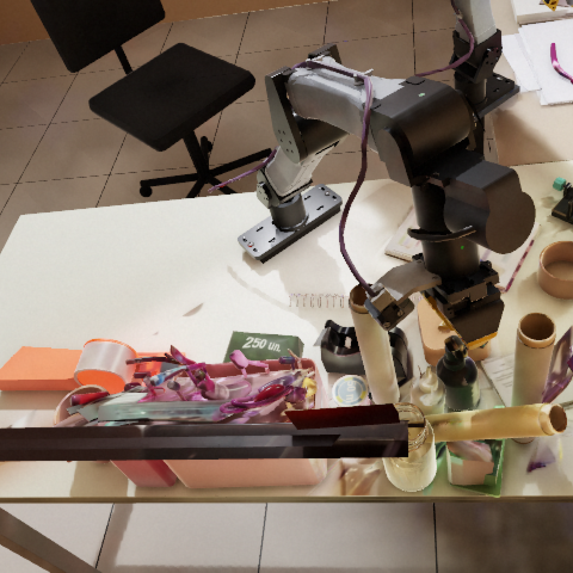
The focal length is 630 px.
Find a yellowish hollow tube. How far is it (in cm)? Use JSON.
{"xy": [498, 427], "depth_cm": 70.1}
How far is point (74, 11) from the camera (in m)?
1.946
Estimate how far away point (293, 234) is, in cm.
113.0
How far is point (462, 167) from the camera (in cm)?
56.3
